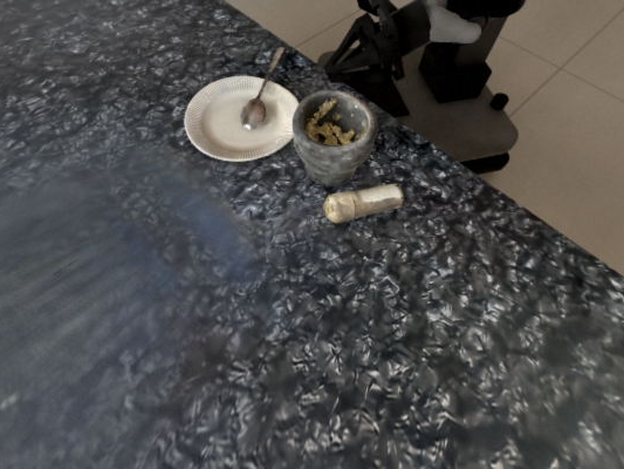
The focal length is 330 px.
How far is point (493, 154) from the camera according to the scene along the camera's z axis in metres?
0.923

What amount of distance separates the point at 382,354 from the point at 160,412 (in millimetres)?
246

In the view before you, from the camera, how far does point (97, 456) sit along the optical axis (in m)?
0.333

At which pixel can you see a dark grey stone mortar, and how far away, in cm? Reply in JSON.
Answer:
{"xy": [336, 106], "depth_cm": 45.1}

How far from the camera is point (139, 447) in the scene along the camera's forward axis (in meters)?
0.337

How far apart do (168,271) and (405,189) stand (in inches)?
13.52

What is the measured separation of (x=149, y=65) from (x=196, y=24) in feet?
0.460

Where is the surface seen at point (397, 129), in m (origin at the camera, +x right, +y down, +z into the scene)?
(0.139, -0.169, 0.538)

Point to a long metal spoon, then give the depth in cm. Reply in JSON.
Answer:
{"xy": [249, 110], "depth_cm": 52.6}

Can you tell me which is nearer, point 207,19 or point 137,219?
point 137,219

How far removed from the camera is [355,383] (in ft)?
1.199

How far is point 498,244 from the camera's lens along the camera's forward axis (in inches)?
17.54

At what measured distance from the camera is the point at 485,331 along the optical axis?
393 millimetres

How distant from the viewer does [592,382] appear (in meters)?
0.368

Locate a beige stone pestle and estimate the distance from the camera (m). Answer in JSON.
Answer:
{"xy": [348, 199], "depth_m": 0.428}

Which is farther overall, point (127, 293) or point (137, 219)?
point (137, 219)

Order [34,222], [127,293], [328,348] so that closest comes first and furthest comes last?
[328,348] < [127,293] < [34,222]

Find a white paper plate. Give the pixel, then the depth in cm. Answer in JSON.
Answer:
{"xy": [208, 117], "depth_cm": 54.0}

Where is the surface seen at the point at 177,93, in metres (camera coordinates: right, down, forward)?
(-0.229, -0.241, 0.570)

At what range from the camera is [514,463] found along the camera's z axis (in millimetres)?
333

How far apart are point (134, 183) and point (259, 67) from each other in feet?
0.998
